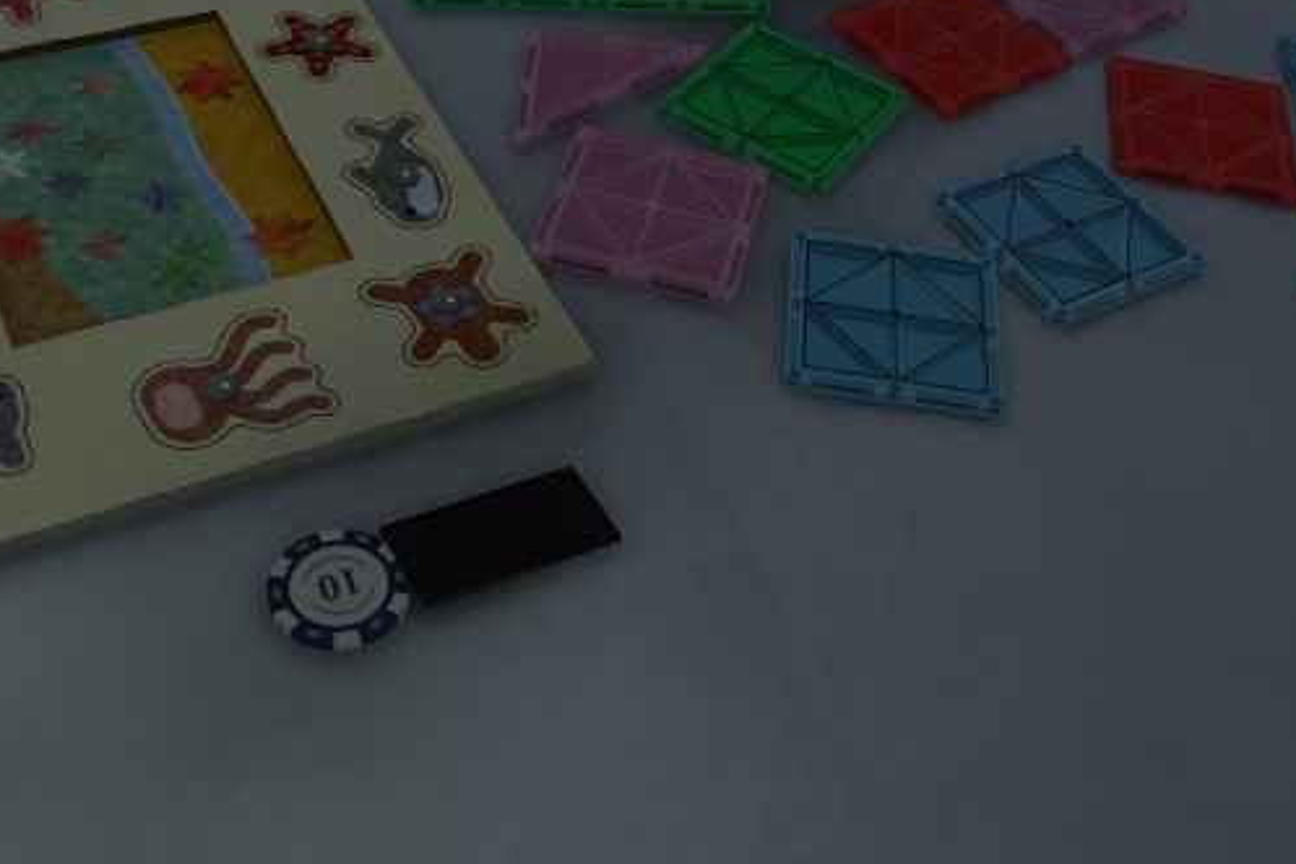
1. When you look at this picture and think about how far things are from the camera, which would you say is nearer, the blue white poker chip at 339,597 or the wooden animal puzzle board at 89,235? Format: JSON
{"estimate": "blue white poker chip"}
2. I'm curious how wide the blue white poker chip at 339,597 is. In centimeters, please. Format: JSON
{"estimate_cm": 4.0}
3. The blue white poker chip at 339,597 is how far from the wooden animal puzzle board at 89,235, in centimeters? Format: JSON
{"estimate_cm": 17.2}
